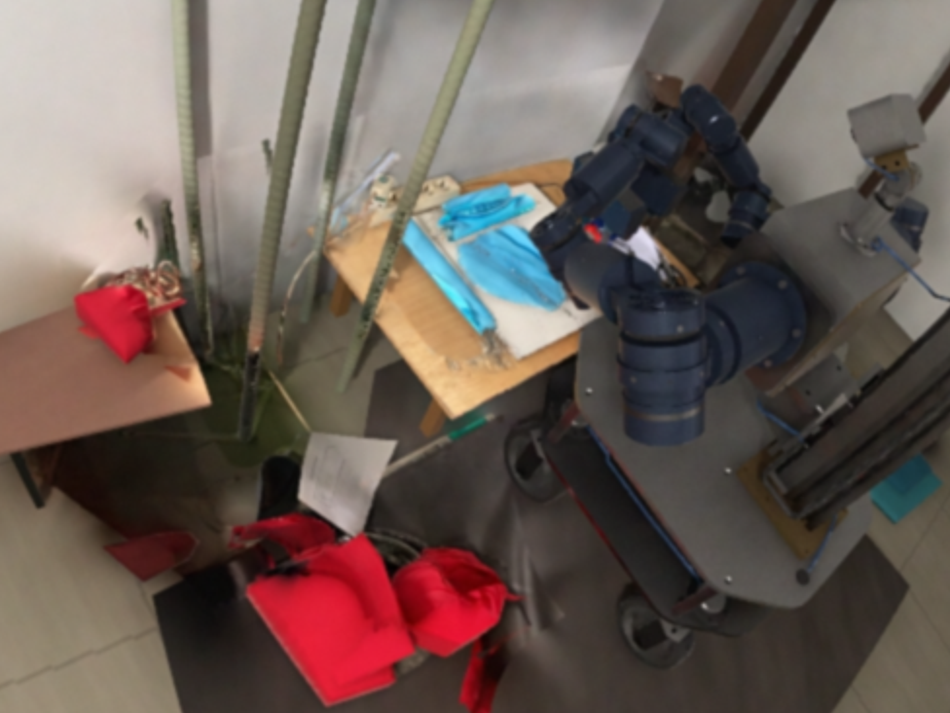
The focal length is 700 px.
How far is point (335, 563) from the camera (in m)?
1.092
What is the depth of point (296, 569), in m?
1.088
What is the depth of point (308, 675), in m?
1.031
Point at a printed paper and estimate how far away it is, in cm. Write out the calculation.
Location: (343, 460)
Endpoints: (303, 461), (375, 488)
Size in the image = √((375 − 303)² + (488 − 461)²) = 77 px
Physical size ≈ 14.9 cm
Depth = focal length × physical size ÷ size in the image = 700 × 14.9 ÷ 77 = 135.5 cm
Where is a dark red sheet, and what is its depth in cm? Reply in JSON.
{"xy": [158, 558], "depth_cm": 110.7}
